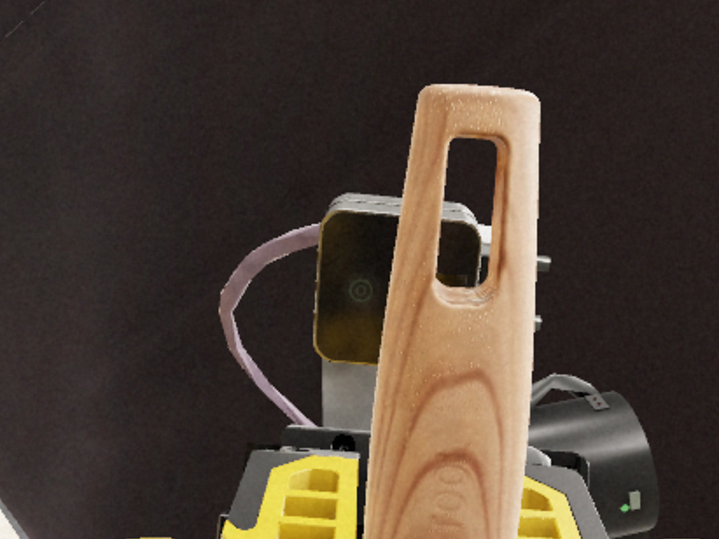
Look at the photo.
Could you estimate how far the surface at 649,515 is from the camera? around 257 mm
Report the point-to-point distance between the surface at 424,289 and the surface at 406,312. around 4 mm
How distant is the surface at 637,497 from the surface at 649,515? around 12 mm
How much is the distance from the surface at 401,266 to the surface at 335,368? around 119 mm
